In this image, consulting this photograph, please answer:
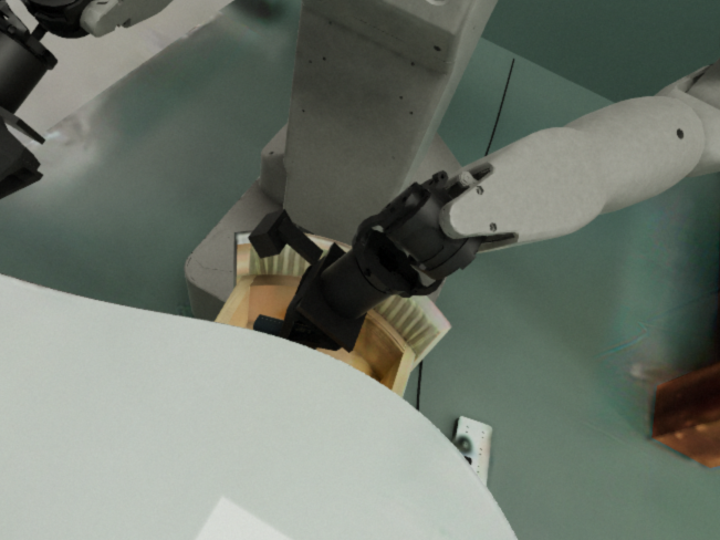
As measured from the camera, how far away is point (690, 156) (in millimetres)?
483

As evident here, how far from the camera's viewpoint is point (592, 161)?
42.9cm

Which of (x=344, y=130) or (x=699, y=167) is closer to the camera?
(x=699, y=167)

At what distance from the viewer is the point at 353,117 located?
0.609m

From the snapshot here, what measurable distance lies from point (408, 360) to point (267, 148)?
65.3 centimetres

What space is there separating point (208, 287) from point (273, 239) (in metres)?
0.588

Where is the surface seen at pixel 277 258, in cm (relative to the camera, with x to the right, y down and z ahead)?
(-9.7, -1.4, 56.5)

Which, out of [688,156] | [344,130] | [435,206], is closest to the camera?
[435,206]

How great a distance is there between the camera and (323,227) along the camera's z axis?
32.08 inches

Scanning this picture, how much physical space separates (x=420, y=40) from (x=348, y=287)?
0.243 meters

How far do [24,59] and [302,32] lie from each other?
27.9 cm

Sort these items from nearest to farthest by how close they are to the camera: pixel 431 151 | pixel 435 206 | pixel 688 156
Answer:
pixel 435 206
pixel 688 156
pixel 431 151

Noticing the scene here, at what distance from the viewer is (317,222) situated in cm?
81.2

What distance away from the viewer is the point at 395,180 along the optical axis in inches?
25.95

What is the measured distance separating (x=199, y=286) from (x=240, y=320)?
39.9 cm

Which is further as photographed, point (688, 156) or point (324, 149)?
point (324, 149)

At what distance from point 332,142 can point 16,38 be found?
0.362m

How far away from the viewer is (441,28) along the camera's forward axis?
16.28 inches

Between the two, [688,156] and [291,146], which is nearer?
[688,156]

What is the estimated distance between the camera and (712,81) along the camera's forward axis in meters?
0.542

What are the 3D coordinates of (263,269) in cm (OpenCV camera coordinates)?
(-11.6, -0.1, 58.2)

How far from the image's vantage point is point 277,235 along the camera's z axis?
441 millimetres

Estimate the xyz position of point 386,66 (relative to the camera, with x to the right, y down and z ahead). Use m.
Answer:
(0.029, -0.225, 0.534)
